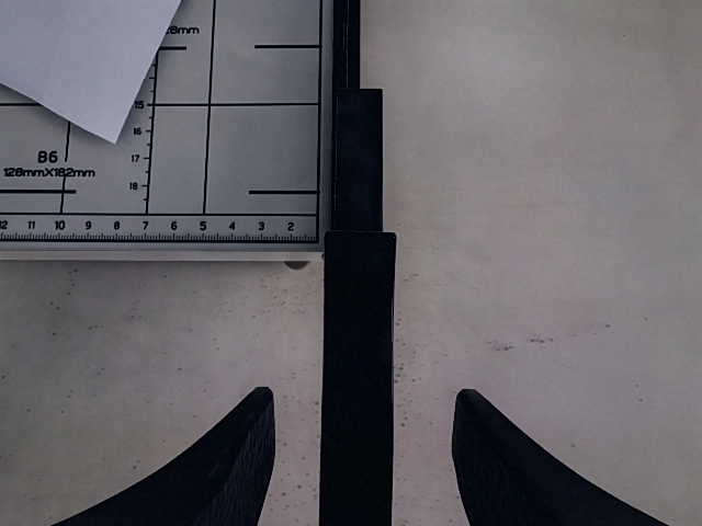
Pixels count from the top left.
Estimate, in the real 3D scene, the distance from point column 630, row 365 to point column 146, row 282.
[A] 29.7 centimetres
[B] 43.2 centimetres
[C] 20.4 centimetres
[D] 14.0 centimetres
C
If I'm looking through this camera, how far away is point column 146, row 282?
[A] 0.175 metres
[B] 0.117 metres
A
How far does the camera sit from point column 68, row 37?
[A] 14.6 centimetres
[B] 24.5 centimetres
A
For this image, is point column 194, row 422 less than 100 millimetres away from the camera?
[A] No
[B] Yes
A
